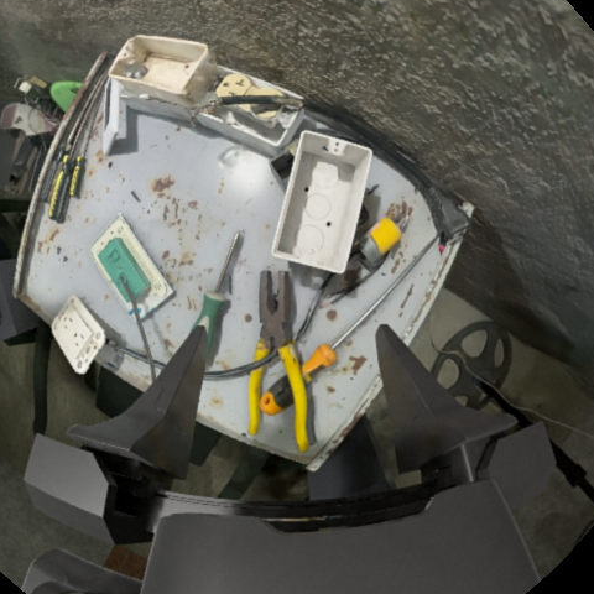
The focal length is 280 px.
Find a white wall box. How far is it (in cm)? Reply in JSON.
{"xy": [312, 210], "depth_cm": 25.0}
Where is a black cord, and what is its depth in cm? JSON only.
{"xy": [451, 215], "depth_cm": 24.2}
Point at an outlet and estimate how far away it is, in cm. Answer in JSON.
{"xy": [137, 280], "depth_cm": 28.9}
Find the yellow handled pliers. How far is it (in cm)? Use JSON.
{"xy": [272, 326], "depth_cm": 29.0}
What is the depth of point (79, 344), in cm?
26.8
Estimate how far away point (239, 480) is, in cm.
40.3
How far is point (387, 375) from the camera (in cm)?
11.7
